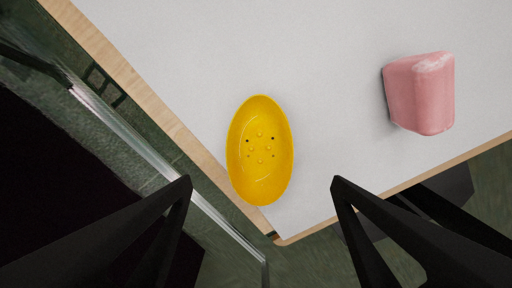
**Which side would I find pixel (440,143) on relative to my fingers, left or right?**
right

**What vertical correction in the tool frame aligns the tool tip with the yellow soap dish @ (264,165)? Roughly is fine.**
5 centimeters down

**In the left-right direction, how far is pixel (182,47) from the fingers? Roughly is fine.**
9 centimeters left

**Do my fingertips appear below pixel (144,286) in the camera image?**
no

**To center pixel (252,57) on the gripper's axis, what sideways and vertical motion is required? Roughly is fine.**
1 centimeter left / 7 centimeters up

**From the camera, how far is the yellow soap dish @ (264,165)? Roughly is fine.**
21 centimeters

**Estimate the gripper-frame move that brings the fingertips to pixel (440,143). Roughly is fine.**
25 centimeters right, 3 centimeters down and 11 centimeters forward

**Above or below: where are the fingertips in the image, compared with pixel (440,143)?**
below

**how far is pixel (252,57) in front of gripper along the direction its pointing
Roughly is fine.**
13 centimeters

